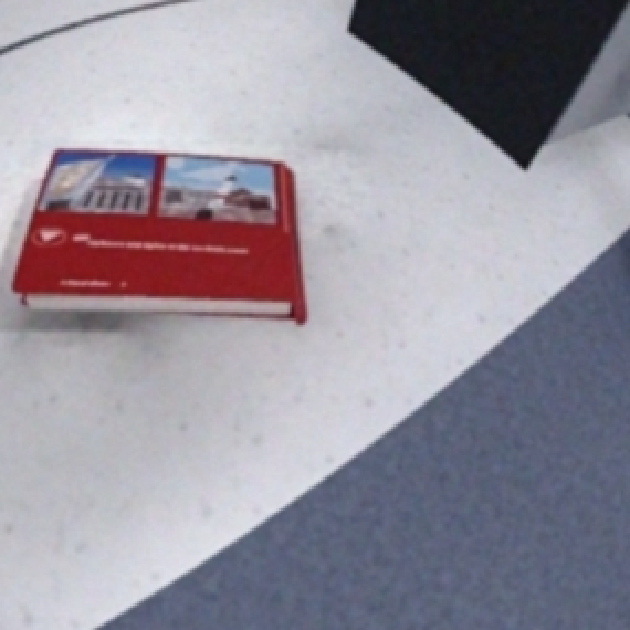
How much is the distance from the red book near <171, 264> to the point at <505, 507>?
22.3 centimetres

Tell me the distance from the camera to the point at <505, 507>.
24.3 centimetres

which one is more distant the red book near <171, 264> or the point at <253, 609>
the red book near <171, 264>

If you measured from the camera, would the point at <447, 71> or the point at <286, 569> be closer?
the point at <286, 569>

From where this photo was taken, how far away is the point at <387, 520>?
23.1 centimetres

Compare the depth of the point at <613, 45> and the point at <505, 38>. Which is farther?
the point at <505, 38>

